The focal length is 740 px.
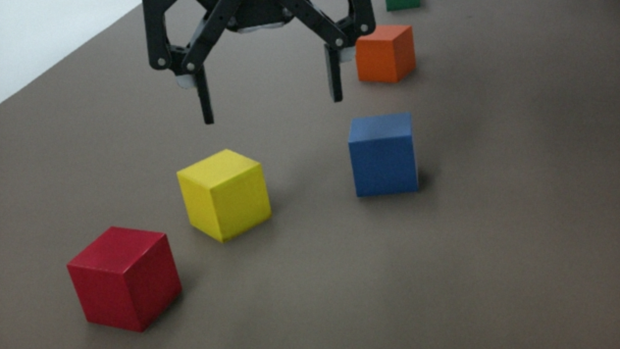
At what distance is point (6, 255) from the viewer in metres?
0.607

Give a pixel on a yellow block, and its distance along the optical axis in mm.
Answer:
(217, 187), 549 mm

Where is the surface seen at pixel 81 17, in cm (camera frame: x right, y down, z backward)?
(-41.9, -28.9, -136.0)

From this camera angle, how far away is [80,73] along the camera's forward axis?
103.6 centimetres

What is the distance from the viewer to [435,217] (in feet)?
1.792

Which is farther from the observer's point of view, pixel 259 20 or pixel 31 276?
pixel 31 276

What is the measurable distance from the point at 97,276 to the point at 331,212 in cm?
18.9

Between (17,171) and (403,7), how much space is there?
57.9 cm

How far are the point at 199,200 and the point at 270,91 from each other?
311 millimetres

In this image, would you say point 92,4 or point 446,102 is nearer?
point 446,102

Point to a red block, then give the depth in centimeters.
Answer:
[113,279], 46.9 centimeters

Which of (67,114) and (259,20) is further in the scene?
(67,114)

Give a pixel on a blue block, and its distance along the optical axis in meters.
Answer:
(383, 150), 0.570 meters

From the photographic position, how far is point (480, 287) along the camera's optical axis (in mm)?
464

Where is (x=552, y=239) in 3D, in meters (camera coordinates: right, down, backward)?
(0.163, 0.044, -0.497)

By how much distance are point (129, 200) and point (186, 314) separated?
0.638 feet

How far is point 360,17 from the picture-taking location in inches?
19.29

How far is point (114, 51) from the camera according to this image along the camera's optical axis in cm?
110.9

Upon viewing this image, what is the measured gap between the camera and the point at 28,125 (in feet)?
2.876

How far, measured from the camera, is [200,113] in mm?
826
